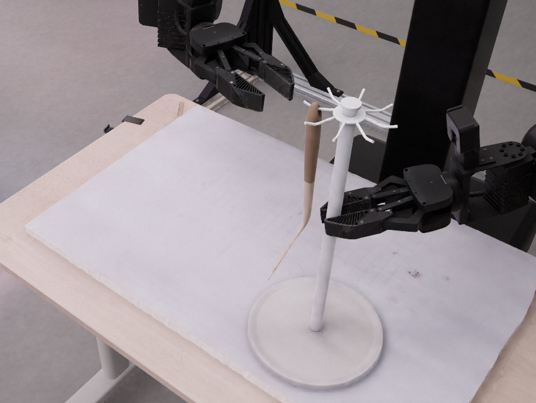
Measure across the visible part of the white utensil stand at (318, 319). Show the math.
Physical span ≈ 20.8 cm
Edge pixels: (279, 282), (371, 369)
Apparent span = √((371 - 279)² + (369 - 282)²) = 127 px
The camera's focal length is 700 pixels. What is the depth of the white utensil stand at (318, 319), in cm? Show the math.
Depth = focal length × physical span / apparent span = 700 × 20.8 / 127 = 114.6 cm
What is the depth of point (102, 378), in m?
1.694
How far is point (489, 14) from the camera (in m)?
1.397
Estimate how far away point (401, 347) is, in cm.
109.0
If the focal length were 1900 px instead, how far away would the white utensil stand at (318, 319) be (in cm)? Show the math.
Depth = focal length × physical span / apparent span = 1900 × 20.8 / 127 = 311.2 cm
